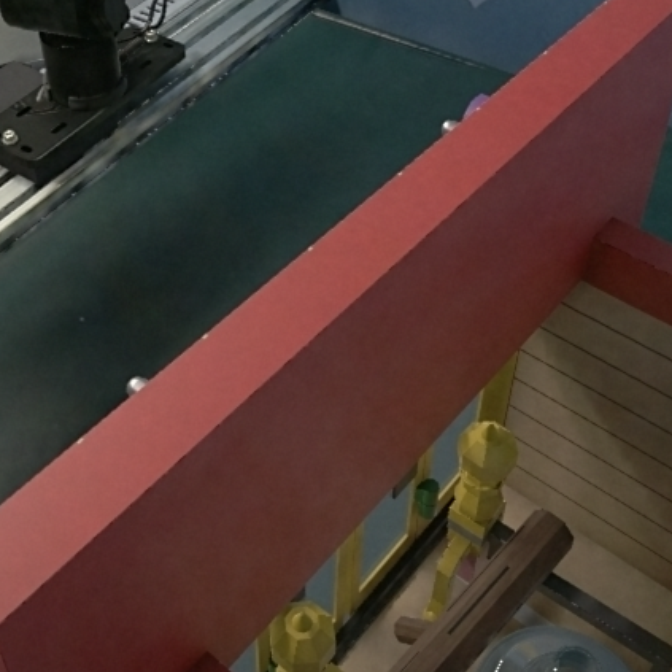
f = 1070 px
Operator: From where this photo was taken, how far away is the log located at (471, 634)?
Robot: It's roughly 498mm from the lens.
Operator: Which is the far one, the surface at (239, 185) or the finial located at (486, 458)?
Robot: Farther: the surface at (239, 185)
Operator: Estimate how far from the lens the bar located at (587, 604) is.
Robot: I'd estimate 533mm.
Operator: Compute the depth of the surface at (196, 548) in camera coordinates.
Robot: Looks like 303mm.
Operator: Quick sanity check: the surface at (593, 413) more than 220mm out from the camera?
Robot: Yes
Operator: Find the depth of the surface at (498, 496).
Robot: It's roughly 526mm from the lens.
